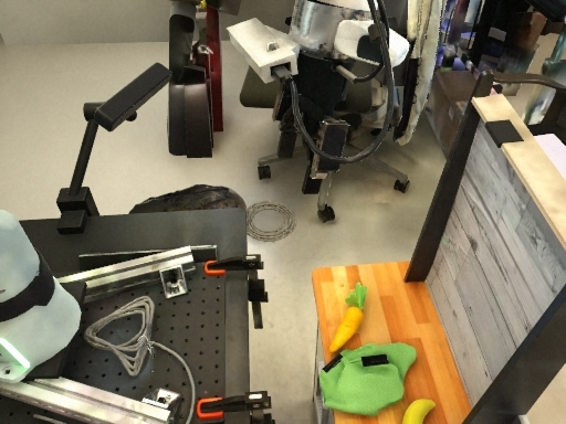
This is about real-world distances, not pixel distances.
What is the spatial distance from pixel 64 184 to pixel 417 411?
1.851 meters

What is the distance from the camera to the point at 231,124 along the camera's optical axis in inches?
98.16

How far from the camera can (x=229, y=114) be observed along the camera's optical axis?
2555 millimetres

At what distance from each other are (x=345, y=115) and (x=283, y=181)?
1.463 ft

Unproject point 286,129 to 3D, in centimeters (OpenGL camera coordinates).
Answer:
(0.5, 10.9, -65.4)

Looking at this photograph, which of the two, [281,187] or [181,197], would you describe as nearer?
[181,197]

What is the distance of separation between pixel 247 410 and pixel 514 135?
547 millimetres

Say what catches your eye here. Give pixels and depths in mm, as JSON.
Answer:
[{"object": "green towel", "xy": [348, 372], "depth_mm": 916}, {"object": "yellow toy food", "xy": [421, 406], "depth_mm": 859}, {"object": "carrot", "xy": [355, 319], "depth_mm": 977}]

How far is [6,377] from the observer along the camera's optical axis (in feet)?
2.357

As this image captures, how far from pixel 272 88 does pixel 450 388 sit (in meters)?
1.146

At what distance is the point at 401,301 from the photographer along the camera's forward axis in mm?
1047

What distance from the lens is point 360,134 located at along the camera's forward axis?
7.276ft

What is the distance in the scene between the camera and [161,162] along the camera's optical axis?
2285mm

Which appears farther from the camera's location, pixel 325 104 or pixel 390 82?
pixel 325 104

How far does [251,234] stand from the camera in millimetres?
1963

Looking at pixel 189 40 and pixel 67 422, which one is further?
pixel 189 40

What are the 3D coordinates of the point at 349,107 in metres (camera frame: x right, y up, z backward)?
(0.226, 0.354, -1.674)

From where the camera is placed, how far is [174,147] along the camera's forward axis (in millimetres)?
2286
